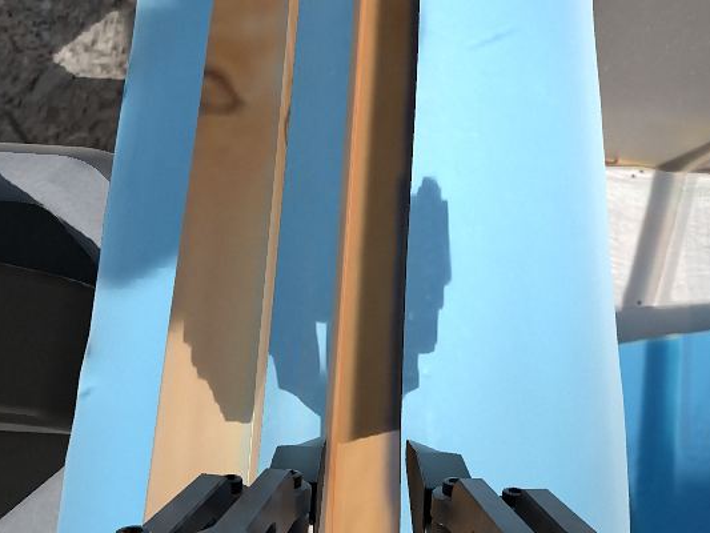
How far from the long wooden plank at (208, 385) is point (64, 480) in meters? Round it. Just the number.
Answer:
0.11
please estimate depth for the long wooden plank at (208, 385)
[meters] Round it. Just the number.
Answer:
0.22
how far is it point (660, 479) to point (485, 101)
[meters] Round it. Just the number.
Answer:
0.55
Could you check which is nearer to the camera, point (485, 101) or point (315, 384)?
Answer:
point (315, 384)
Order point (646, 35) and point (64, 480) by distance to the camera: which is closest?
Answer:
point (64, 480)
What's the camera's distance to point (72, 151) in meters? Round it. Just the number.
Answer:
0.78
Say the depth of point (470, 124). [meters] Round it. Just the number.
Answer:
0.29
